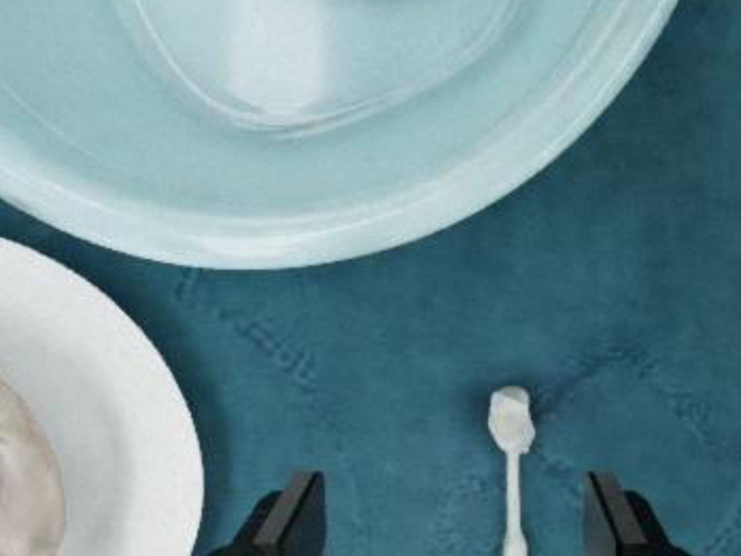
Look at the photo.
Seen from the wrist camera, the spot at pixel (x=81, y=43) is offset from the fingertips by 137 millimetres to the left.
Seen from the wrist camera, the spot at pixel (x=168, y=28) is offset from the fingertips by 115 millimetres to the left.
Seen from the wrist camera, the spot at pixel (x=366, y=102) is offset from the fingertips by 38 millimetres to the left.
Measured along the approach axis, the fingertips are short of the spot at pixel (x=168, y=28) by 119 millimetres.
